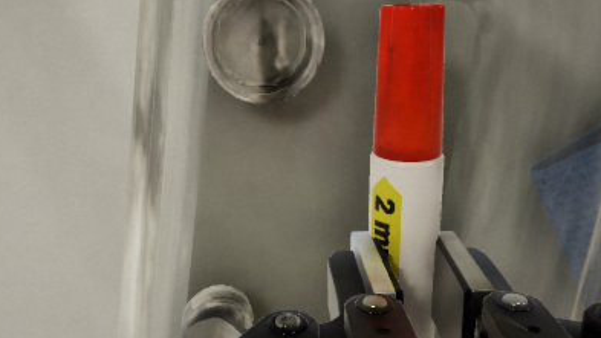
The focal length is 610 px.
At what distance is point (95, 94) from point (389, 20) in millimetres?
78

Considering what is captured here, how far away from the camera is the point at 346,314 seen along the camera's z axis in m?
0.121

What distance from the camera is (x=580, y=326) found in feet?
0.410

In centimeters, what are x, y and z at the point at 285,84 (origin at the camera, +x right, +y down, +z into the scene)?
(-0.4, -2.3, 16.9)

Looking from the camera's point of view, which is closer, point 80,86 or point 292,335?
point 292,335

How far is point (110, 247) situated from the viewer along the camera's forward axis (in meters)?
0.172

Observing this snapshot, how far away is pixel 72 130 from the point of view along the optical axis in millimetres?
161

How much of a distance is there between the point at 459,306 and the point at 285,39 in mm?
82

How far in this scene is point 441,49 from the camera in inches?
5.67

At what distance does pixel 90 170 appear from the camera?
0.165 metres

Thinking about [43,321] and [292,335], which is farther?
[43,321]

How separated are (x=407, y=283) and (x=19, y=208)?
0.346 ft

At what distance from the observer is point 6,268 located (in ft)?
0.545

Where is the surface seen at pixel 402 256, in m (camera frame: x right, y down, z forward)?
(0.026, 0.022, 0.155)

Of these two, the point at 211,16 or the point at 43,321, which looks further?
the point at 43,321

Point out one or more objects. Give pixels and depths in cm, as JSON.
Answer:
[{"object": "clear cap", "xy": [262, 20], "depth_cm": 16.3}]

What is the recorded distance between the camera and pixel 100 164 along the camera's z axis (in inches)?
6.51

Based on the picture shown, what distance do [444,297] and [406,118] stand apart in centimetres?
4.4
